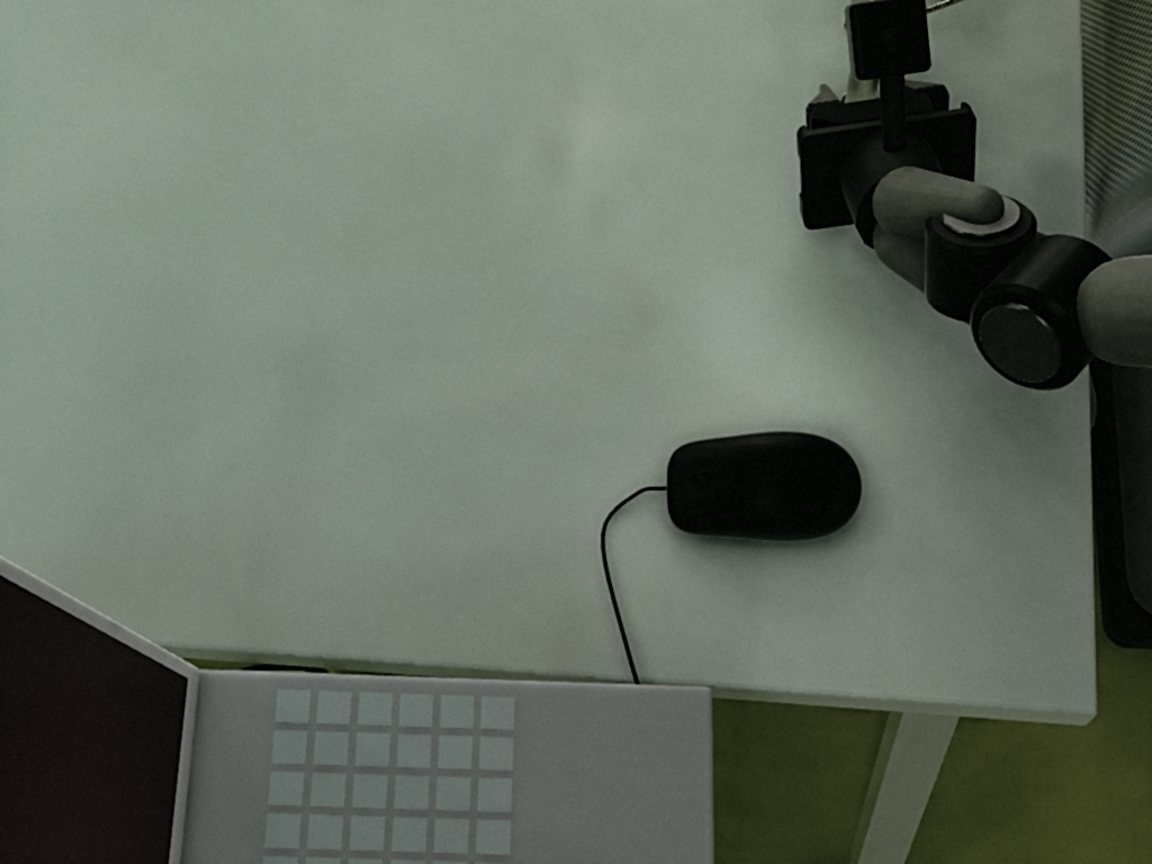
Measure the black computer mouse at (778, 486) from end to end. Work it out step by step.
Real size ≈ 11.1 cm
Edge pixels: (667, 486), (861, 486)
Size in pixels = 861 - 667 = 194 px
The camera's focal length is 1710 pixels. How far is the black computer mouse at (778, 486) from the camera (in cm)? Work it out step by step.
Distance = focal length × real size / size in pixels = 1710 × 11.1 / 194 = 97.8 cm
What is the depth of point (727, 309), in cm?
104.5
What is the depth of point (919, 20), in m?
0.934
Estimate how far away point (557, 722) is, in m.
0.780
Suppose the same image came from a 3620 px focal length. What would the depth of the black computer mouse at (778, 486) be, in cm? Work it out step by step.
Distance = focal length × real size / size in pixels = 3620 × 11.1 / 194 = 207.1 cm
